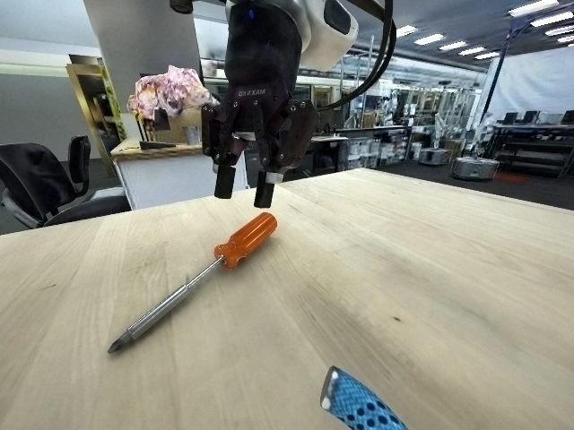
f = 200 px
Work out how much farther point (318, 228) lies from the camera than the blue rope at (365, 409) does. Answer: About 0.238 meters
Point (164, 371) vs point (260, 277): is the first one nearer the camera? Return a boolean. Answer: True
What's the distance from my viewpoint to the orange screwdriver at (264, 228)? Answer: About 0.248 meters
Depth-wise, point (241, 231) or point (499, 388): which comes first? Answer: Point (499, 388)
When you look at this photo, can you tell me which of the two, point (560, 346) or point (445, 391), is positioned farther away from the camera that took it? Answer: Point (560, 346)
